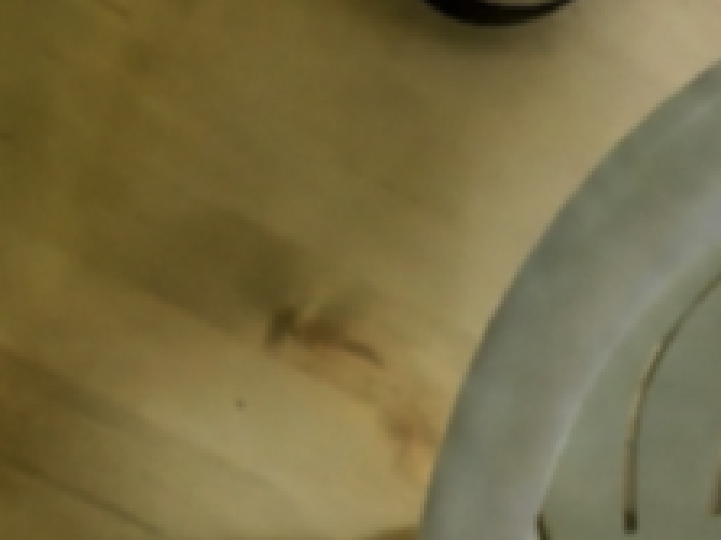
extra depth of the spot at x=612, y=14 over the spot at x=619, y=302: 19.8 cm
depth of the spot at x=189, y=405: 65.1 cm
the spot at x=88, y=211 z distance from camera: 65.4 cm
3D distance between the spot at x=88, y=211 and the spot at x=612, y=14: 12.6 cm
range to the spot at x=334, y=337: 66.7 cm
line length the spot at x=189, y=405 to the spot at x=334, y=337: 3.4 cm
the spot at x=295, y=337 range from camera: 66.3 cm
